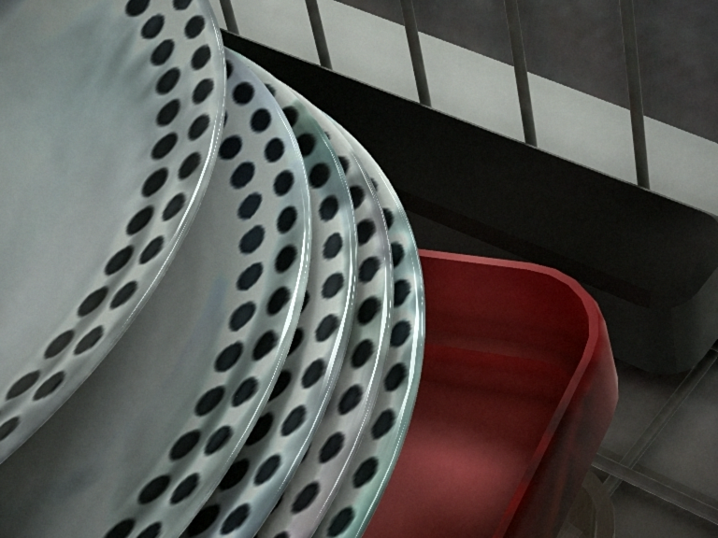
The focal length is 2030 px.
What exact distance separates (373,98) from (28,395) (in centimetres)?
18.4

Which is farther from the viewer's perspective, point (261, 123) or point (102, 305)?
point (261, 123)

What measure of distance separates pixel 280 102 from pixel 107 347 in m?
0.106

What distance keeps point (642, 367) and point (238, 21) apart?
20.0cm

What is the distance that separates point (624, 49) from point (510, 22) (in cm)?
3.4

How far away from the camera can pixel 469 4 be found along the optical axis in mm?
537

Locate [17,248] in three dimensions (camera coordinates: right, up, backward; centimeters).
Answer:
(-7.4, 0.4, -43.9)

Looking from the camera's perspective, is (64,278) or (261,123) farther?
(261,123)

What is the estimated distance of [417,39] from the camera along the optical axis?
540mm

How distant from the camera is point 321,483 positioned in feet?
1.259

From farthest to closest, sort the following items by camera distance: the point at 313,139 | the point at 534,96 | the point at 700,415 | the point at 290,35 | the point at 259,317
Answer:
the point at 290,35
the point at 534,96
the point at 700,415
the point at 313,139
the point at 259,317

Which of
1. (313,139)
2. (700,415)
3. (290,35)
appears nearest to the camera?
(313,139)

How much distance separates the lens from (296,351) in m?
0.409

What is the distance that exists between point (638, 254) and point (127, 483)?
0.492ft

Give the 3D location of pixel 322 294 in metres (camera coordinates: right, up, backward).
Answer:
(-0.008, -0.005, -0.418)

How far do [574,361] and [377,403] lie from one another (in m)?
0.064

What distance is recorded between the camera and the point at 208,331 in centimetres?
42.0

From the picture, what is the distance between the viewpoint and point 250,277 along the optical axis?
42.5 centimetres

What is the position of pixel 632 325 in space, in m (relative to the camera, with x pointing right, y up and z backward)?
(0.065, -0.014, -0.485)

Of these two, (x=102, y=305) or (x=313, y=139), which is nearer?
(x=102, y=305)

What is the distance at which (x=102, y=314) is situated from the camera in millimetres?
392

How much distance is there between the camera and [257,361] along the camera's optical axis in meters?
0.401

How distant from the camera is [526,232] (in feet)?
1.626
